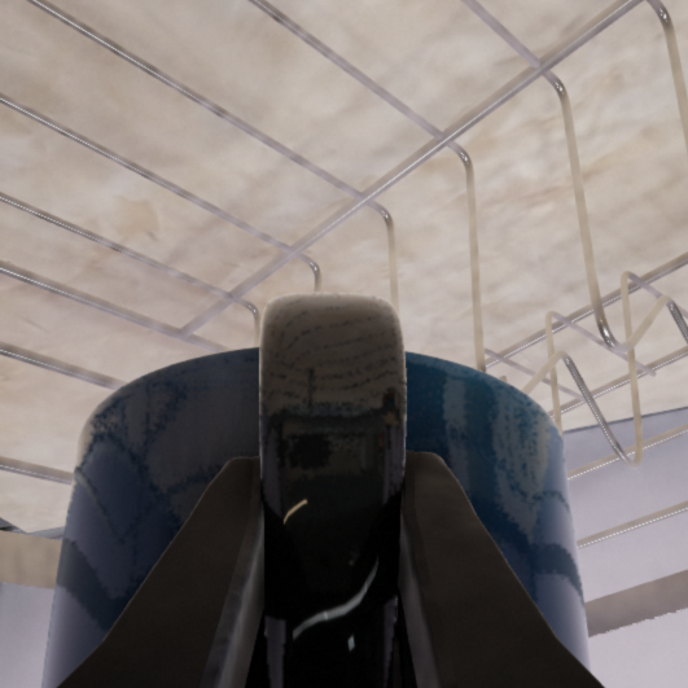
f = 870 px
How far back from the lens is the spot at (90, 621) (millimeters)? 119 millimeters
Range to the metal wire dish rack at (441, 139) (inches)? 8.9 inches
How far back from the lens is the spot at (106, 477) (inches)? 5.1 inches
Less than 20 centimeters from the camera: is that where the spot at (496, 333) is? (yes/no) no
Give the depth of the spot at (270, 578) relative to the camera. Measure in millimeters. 81 millimeters
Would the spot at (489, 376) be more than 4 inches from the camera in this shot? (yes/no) yes
